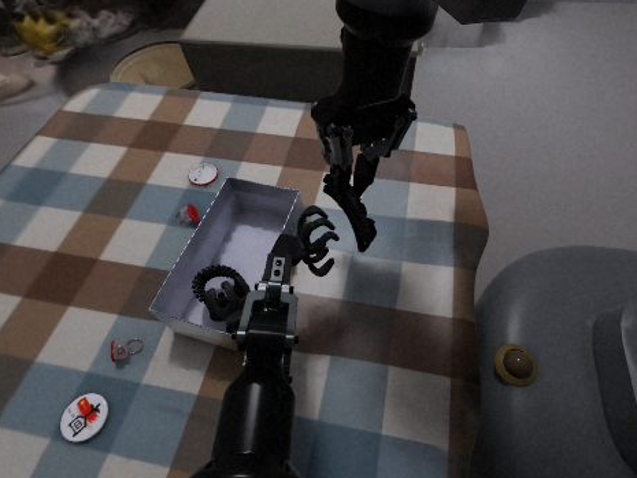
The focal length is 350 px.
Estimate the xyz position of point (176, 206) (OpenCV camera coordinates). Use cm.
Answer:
(-20.0, -4.6, 51.6)

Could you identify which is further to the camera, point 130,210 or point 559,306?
point 559,306

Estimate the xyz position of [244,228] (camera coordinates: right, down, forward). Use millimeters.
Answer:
(-98, -14, 481)

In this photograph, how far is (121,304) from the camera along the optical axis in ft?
1.444

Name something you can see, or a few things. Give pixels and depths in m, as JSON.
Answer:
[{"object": "black coil hair tie", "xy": [229, 270], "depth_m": 0.415}, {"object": "long black hair clip", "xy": [359, 214], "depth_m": 0.359}, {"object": "white pin badge", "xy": [81, 417], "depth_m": 0.370}]

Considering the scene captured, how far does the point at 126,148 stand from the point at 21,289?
250 millimetres

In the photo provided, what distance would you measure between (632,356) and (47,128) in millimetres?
951

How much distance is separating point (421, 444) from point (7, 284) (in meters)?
0.526

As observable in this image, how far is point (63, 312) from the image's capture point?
0.441m

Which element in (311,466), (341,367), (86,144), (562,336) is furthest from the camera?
(86,144)

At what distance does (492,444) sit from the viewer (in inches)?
19.40

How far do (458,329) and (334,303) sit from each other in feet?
0.467

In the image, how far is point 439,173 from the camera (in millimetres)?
509

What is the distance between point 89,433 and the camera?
0.362 metres

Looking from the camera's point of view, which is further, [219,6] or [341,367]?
[219,6]

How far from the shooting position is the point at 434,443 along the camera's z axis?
33.0cm

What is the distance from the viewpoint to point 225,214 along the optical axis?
46.5 cm

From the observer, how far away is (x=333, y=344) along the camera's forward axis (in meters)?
0.391
